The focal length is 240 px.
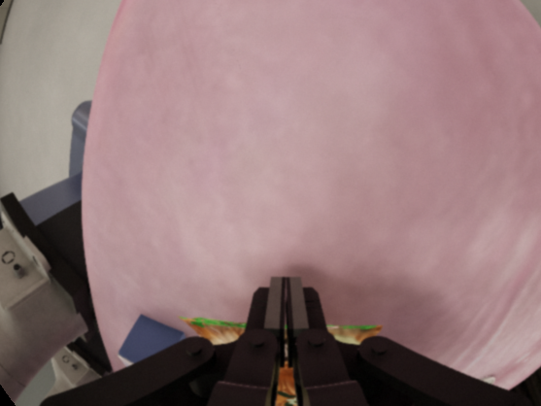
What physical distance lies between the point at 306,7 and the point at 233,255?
132mm

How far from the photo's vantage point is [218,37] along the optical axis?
0.087 m

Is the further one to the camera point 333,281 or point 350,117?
point 333,281

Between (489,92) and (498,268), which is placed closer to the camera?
(489,92)

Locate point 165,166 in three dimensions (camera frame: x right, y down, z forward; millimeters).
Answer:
(-57, -19, 119)

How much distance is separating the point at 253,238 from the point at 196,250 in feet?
0.130

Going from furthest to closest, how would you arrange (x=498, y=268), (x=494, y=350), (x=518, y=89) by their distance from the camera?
(x=494, y=350) > (x=498, y=268) > (x=518, y=89)

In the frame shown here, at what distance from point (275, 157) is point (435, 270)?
0.112 meters

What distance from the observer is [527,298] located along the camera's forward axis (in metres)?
0.102

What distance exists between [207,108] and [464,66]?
4.86 inches

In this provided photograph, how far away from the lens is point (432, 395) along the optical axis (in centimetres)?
3.3

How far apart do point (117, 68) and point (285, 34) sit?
0.099 meters

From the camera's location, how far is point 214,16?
0.083 metres

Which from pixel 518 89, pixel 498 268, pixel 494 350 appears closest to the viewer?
pixel 518 89

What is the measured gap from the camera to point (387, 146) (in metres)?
0.092

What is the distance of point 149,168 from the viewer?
122 mm

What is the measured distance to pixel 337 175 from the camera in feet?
0.335

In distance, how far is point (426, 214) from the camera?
0.099 meters

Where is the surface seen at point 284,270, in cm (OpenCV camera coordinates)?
(0.7, 3.8, 12.9)

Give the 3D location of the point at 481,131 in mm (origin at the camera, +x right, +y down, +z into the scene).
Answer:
(100, -34, 77)

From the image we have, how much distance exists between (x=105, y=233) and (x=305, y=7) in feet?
0.653

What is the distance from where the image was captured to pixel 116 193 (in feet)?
0.446
